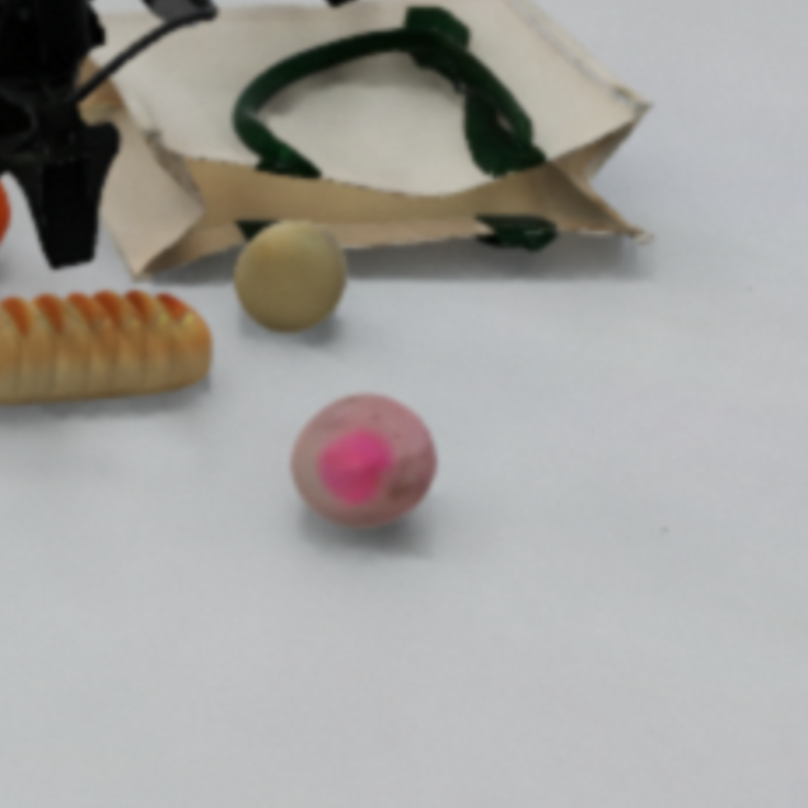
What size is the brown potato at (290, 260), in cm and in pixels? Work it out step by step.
Actual size ≈ 5.9 cm
Edge pixels: (290, 221), (290, 332)
Size in pixels = 332 − 221 = 111 px
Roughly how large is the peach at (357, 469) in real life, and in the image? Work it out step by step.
Actual size ≈ 6.5 cm
Edge pixels: (315, 512), (413, 413)
Size in pixels = √((413 − 315)² + (512 − 413)²) = 139 px
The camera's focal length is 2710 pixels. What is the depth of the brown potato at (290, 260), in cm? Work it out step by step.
Distance = focal length × actual size ÷ size in pixels = 2710 × 5.9 ÷ 111 = 144.0 cm
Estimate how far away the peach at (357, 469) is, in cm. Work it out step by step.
Distance = focal length × actual size ÷ size in pixels = 2710 × 6.5 ÷ 139 = 126.7 cm
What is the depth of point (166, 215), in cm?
149.6
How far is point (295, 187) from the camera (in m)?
1.578
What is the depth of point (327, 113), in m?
1.596
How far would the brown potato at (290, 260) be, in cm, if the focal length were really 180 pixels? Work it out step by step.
Distance = focal length × actual size ÷ size in pixels = 180 × 5.9 ÷ 111 = 9.6 cm
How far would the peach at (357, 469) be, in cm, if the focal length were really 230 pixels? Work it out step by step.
Distance = focal length × actual size ÷ size in pixels = 230 × 6.5 ÷ 139 = 10.8 cm
